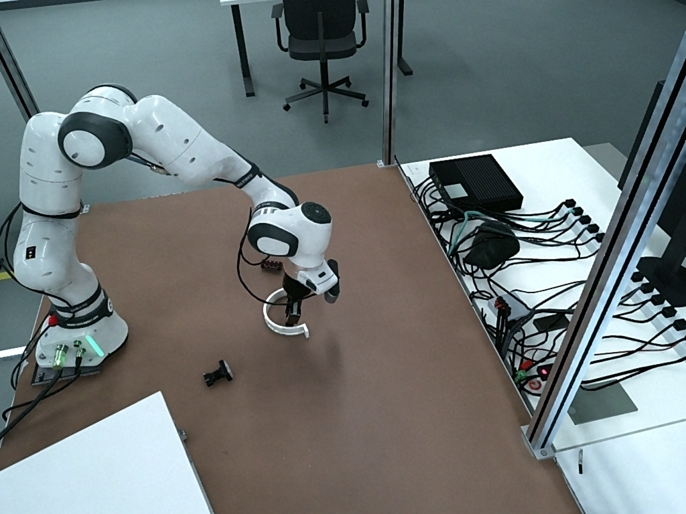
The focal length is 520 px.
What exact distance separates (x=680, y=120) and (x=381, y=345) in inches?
35.66

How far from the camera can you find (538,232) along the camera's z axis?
1697mm

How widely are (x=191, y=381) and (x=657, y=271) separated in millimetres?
1325

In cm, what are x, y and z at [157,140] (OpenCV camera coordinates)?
(-34.2, -21.6, 97.0)

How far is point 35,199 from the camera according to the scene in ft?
3.379

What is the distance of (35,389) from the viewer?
1307 millimetres

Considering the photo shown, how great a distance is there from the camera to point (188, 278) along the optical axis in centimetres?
157.7

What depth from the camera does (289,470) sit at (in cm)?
113.2

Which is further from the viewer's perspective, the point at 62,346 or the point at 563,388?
the point at 62,346

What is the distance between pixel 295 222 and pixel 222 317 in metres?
0.484

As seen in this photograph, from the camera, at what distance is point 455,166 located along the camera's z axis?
1.904 meters

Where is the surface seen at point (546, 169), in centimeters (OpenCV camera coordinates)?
(76.0, -32.7, 196.3)

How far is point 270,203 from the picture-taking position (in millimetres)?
1159

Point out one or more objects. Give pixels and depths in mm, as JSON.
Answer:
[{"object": "black push switch", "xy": [224, 371], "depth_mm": 1284}, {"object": "white pipe clamp", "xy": [287, 332], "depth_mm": 1403}]

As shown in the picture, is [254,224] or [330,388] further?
[330,388]

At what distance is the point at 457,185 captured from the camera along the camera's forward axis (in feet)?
5.964

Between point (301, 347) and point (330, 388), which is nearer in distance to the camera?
point (330, 388)

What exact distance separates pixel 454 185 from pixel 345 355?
0.787 m
